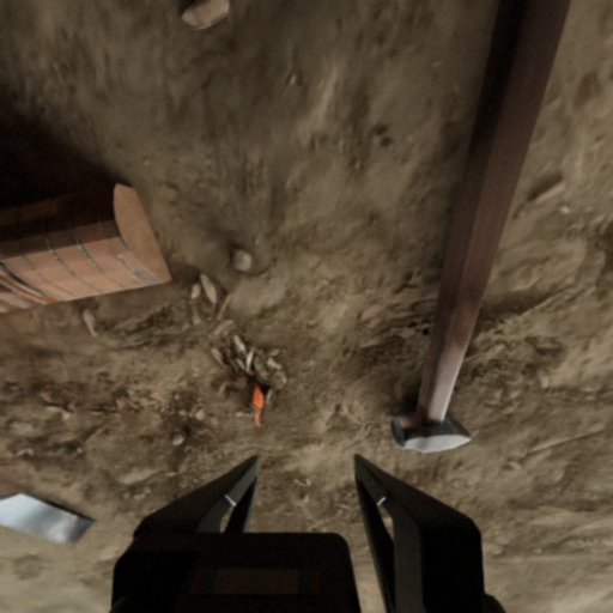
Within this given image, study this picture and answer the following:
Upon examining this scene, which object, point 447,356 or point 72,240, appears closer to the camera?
point 72,240

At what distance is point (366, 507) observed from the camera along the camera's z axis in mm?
112

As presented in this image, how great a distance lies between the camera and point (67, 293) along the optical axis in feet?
0.518

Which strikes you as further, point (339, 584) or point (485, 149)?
point (485, 149)

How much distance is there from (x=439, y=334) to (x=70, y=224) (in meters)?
0.287

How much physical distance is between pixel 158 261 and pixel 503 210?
0.256 meters

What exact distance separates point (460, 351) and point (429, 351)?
23 mm

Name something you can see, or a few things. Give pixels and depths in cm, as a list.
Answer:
- grooved wooden block (54, 243): 13.1 cm
- hammer (479, 223): 13.0 cm
- small offcut (200, 19): 11.2 cm
- chisel (49, 522): 25.4 cm

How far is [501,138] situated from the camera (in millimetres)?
114

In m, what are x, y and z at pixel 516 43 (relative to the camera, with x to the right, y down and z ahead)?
(0.110, -0.138, 0.100)

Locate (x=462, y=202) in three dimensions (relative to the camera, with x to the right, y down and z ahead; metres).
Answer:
(0.109, -0.072, 0.134)

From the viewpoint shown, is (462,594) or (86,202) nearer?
(462,594)

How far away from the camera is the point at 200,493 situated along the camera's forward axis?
3.27 inches

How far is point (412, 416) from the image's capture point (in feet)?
0.697

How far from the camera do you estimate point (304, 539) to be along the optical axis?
0.060 m

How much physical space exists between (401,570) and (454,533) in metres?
0.032

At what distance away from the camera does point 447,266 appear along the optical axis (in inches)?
5.94

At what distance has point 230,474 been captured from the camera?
0.102 m
